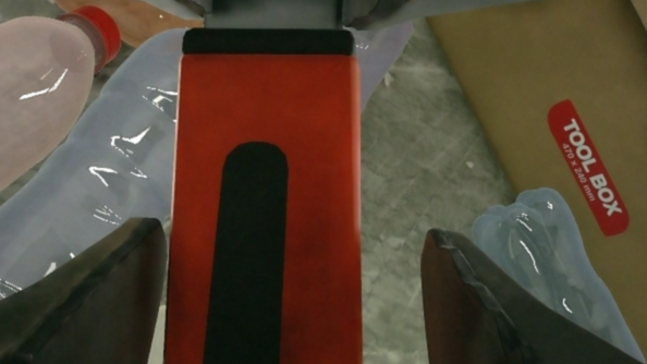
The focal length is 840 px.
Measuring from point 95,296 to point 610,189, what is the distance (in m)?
0.423

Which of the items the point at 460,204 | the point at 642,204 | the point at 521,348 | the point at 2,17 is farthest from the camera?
the point at 460,204

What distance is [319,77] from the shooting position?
0.442ft

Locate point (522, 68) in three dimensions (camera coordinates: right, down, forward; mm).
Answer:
(118, -68, 503)

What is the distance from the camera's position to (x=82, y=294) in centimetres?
10.7

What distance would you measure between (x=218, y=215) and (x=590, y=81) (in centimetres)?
37.9

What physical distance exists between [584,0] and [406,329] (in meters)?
0.205

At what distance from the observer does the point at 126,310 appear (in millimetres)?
128

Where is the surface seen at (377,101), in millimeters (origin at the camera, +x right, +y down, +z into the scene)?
(33, -49, 513)

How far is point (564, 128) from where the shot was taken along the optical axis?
49.5 cm

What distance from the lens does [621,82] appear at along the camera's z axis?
453mm

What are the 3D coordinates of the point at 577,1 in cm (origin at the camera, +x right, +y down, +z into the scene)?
(13.7, -9.7, 45.5)

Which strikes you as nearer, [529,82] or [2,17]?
[2,17]

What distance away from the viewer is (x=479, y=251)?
135 millimetres

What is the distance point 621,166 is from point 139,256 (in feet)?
1.292

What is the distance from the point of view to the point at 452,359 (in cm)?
12.8

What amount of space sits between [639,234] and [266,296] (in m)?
0.398

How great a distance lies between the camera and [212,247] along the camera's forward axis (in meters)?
0.133

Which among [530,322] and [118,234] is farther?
[118,234]

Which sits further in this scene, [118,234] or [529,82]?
[529,82]

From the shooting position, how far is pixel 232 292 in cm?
13.3

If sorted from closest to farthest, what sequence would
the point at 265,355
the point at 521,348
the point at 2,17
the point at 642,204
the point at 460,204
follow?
the point at 521,348 → the point at 265,355 → the point at 2,17 → the point at 642,204 → the point at 460,204

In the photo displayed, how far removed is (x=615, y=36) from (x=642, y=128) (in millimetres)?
51
